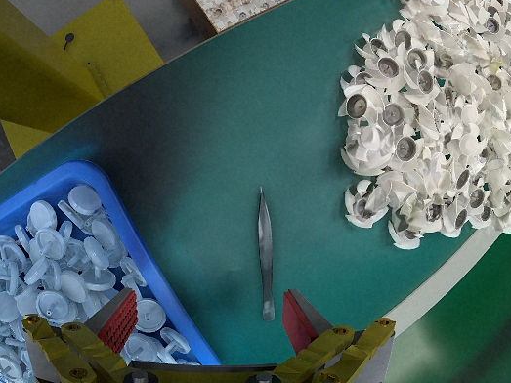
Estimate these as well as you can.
1. Which of the metal tweezers and the rotor at pixel [372, 139] has the smaller distance to the fingertips?
1: the rotor 2: the metal tweezers
2: the metal tweezers
2. Which of point [140, 224] and the round cap at pixel [56, 241] has the smaller distance to the fingertips?
1: point [140, 224] 2: the round cap at pixel [56, 241]
1: point [140, 224]
3. Which of point [327, 221] and point [481, 42] has the smaller distance to the fingertips?
1: point [481, 42] 2: point [327, 221]
2: point [327, 221]
